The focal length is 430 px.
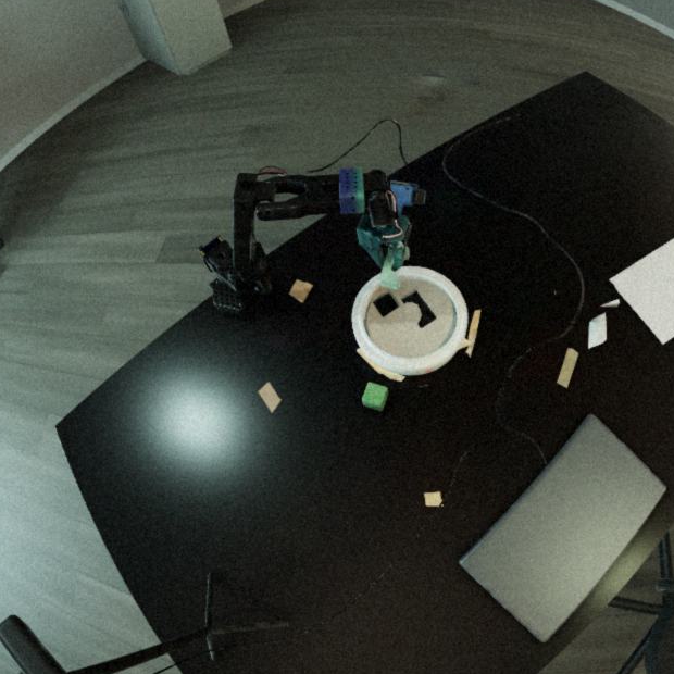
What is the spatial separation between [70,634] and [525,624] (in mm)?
1621

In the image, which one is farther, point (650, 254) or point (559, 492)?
point (650, 254)

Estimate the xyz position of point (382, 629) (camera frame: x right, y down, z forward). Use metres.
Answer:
(0.056, 0.387, 0.479)

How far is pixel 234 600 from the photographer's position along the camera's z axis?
20.52 inches

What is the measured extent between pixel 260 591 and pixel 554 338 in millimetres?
581

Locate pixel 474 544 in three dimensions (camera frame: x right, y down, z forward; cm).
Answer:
(18.3, 27.7, 51.3)

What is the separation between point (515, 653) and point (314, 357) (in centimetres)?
53.2

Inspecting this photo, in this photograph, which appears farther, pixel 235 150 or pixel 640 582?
pixel 235 150

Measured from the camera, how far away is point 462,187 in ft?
2.577

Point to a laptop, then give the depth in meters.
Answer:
[601,491], 0.496 meters

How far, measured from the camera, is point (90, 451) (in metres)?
0.654

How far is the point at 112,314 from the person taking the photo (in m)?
1.725

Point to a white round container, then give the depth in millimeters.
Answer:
(406, 326), 645 millimeters

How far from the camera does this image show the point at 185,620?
0.513 metres

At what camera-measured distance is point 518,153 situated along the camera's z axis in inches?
32.04

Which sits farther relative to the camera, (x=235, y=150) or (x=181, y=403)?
(x=235, y=150)

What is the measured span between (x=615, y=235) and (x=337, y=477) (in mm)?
672

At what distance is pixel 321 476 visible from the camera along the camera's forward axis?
587mm

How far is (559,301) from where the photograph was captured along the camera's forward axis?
0.651m
